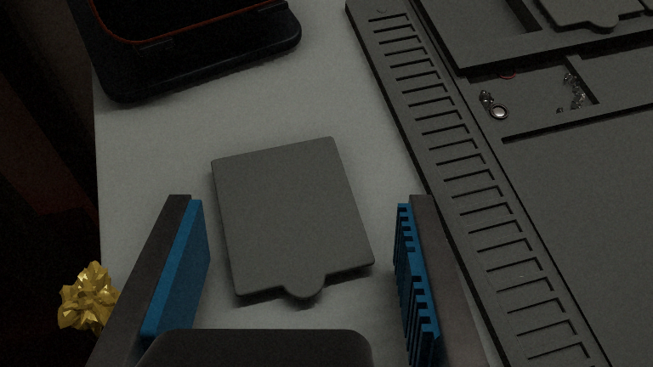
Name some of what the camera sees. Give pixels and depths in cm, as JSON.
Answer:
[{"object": "compartment lid", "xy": [292, 186], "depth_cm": 16.7}]

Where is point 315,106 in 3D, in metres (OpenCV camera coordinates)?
(-0.004, -0.027, 0.192)

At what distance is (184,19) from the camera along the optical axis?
178 millimetres

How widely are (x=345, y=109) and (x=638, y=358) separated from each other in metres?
0.116

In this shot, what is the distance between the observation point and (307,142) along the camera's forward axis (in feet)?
0.580

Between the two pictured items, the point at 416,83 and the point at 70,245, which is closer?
the point at 416,83

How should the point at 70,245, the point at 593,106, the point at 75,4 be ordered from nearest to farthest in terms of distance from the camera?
the point at 593,106 < the point at 75,4 < the point at 70,245

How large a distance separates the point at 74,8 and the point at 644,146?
8.44 inches

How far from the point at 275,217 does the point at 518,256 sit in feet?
0.235

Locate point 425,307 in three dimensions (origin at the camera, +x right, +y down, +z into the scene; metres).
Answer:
(0.021, 0.026, 0.113)

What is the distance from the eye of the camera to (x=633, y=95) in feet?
0.639

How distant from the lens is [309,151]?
0.175 m

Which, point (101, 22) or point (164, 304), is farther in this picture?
point (101, 22)

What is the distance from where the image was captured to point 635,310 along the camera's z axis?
0.151 metres

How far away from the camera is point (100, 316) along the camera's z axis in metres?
0.141

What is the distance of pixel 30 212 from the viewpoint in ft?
1.373

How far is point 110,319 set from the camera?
10.6 cm

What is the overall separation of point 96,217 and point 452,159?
76.5cm
